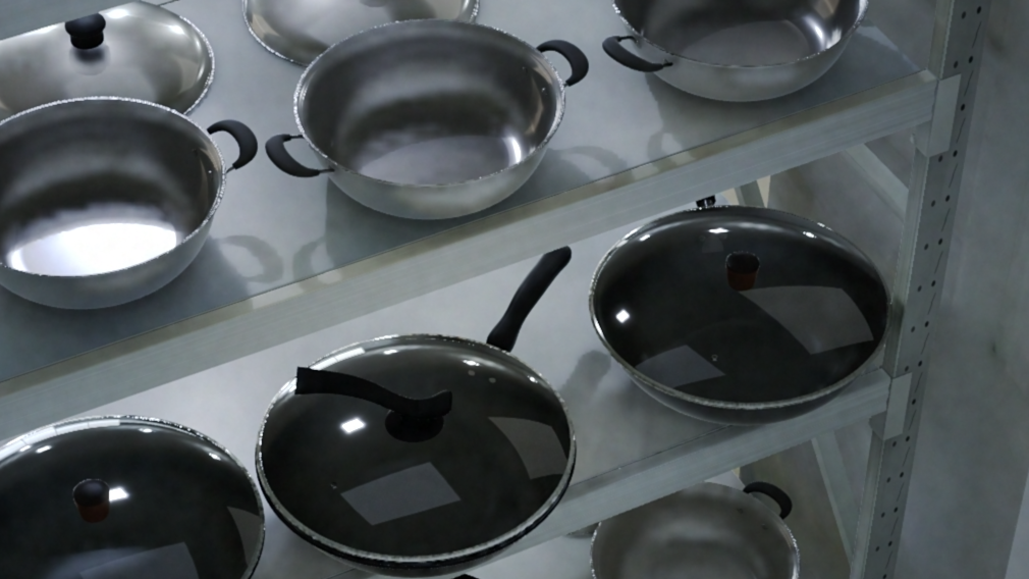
Is the glass lid @ (461,425)'s width under 0.75 meters? Return a boolean.
Answer:
True
Please report the distance between the lens and the steel pot @ (141,185). Use m. Answer in a sentence.
Answer:
The steel pot @ (141,185) has a depth from the camera of 2.34 meters.
